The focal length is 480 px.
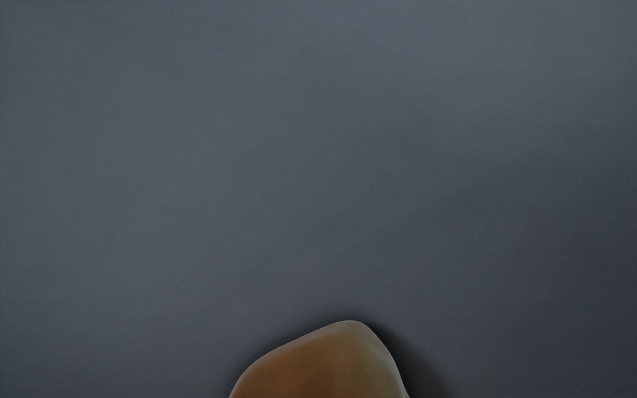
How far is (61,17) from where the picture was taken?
92 mm

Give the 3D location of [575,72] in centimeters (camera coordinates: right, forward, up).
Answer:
(4.9, 9.3, 2.4)

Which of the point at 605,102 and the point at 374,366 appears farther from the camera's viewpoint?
the point at 605,102

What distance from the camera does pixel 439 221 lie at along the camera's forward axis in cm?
9.1

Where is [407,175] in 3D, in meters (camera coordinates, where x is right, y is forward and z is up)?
(0.017, 0.091, 0.004)

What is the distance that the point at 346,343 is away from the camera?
0.074m

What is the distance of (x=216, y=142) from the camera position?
0.298ft

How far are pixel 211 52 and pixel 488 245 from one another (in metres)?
0.063

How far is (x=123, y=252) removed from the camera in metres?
0.089

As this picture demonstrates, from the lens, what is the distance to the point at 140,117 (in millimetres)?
91

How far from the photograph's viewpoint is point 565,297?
0.296 ft

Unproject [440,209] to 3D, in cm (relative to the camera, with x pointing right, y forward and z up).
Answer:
(2.3, 9.1, -0.2)

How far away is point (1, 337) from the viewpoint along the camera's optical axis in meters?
0.087

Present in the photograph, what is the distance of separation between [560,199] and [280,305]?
0.184 ft

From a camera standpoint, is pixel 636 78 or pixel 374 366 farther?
pixel 636 78

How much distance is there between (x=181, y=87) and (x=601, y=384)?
0.095 m

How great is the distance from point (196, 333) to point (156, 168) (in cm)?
3.1

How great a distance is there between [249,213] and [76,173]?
3.3 cm

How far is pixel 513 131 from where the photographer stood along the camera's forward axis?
0.302 feet
